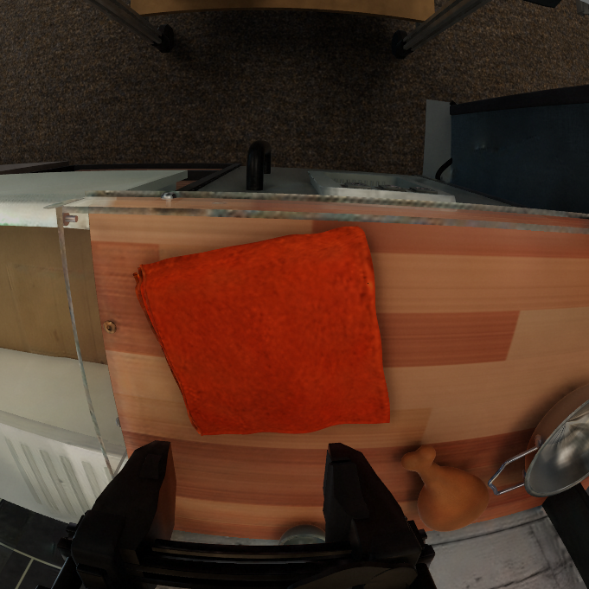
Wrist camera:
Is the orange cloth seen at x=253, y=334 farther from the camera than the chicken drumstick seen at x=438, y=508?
No
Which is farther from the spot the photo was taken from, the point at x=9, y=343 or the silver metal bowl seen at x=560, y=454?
point at x=9, y=343
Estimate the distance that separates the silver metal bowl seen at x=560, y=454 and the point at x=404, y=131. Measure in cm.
58.5
